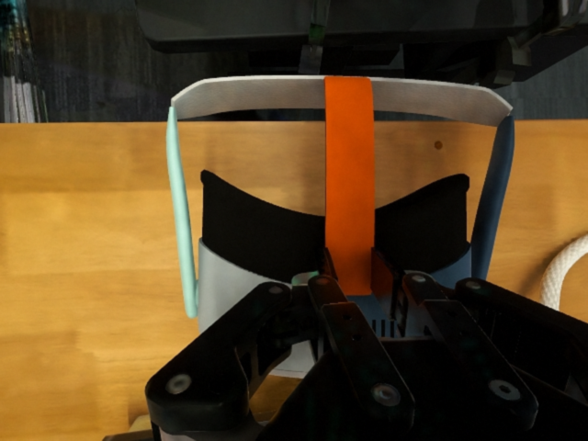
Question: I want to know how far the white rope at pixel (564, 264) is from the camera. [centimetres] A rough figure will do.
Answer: Depth: 31 centimeters.

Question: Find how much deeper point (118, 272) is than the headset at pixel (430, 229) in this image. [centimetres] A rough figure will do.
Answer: By about 13 centimeters.

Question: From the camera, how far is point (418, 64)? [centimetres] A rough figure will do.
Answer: It's about 51 centimeters away.

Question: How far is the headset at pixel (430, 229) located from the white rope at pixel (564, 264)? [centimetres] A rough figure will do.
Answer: My estimate is 23 centimeters.

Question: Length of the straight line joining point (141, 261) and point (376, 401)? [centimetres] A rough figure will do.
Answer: ~29 centimeters

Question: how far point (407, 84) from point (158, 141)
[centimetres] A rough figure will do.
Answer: The distance is about 24 centimeters.

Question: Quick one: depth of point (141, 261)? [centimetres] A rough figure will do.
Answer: Its depth is about 31 centimeters.

